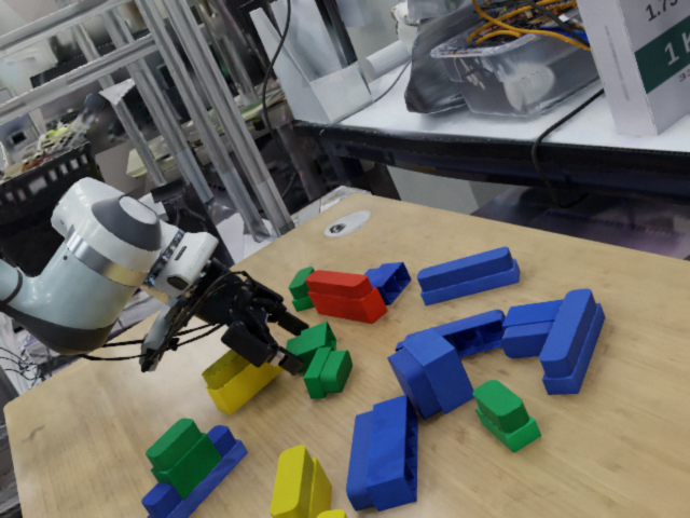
Q1. Which of the large blue block near (x=387, y=464) and point (x=38, y=343) is at the front, depth-wise?
A1. the large blue block near (x=387, y=464)

Q2. Which of point (x=682, y=345) and point (x=439, y=93) is at the front, depth-wise?
A2. point (x=682, y=345)

Q3. Which of point (x=510, y=182) and point (x=454, y=323) is at the front, depth-wise?
A3. point (x=454, y=323)

Q4. What depth does the camera see point (x=397, y=475) at (millimetres)?
A4. approx. 716 millimetres

